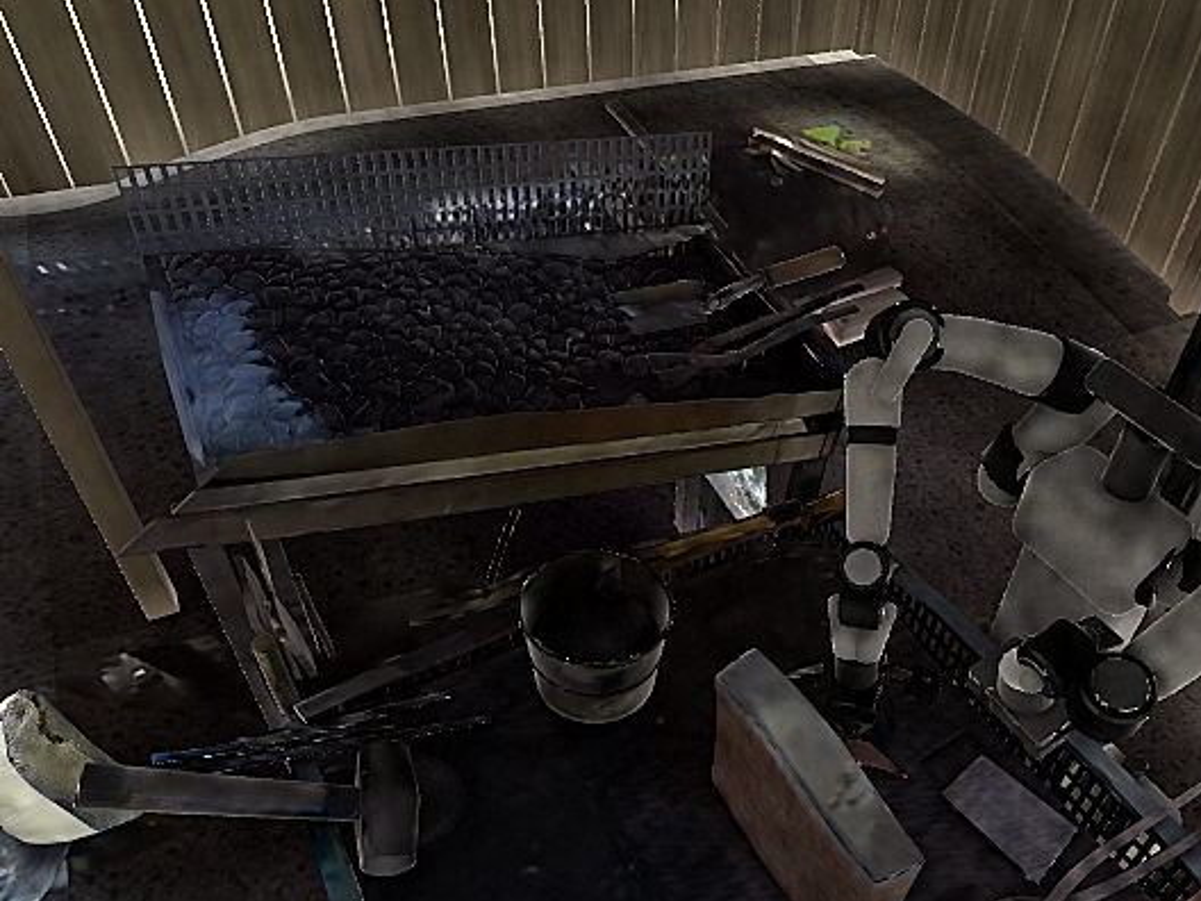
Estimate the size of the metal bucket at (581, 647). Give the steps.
True size ≈ 23.6 cm
Edge pixels: (594, 550), (594, 722)
Apparent size = 722 - 550 = 172 px
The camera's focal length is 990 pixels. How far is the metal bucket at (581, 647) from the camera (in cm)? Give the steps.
Depth = focal length · true size / apparent size = 990 · 23.6 / 172 = 135.8 cm
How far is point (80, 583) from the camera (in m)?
2.112
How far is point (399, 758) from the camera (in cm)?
124.1
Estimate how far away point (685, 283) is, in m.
1.687
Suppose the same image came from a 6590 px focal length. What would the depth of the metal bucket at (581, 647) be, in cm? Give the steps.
Depth = focal length · true size / apparent size = 6590 · 23.6 / 172 = 904.2 cm
